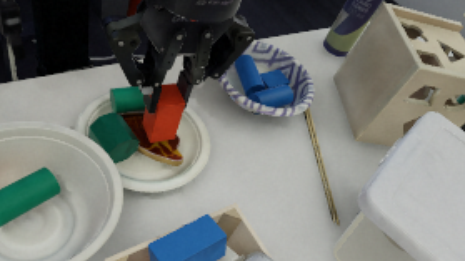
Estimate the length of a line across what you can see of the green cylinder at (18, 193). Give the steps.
Actual size: about 2.8 cm
Edges: (13, 183), (28, 211)
Size in pixels = sqrt((28 - 13)^2 + (211 - 183)^2) = 32 px
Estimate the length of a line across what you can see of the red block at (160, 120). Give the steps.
Actual size: about 6.8 cm
Edges: (154, 142), (171, 83)
Size in pixels = sqrt((171 - 154)^2 + (142 - 83)^2) = 61 px
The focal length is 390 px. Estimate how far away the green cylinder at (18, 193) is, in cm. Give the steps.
Distance from the camera = focal length * actual size / size in pixels = 390 * 2.8 / 32 = 34.1 cm
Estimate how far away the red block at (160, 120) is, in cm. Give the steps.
Distance from the camera = focal length * actual size / size in pixels = 390 * 6.8 / 61 = 43.5 cm
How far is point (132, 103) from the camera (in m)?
0.451
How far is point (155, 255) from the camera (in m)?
0.315
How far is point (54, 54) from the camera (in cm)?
59.7
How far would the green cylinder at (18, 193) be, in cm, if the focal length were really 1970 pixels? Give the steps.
Distance from the camera = focal length * actual size / size in pixels = 1970 * 2.8 / 32 = 172.4 cm
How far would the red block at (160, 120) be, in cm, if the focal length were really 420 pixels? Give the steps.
Distance from the camera = focal length * actual size / size in pixels = 420 * 6.8 / 61 = 46.8 cm
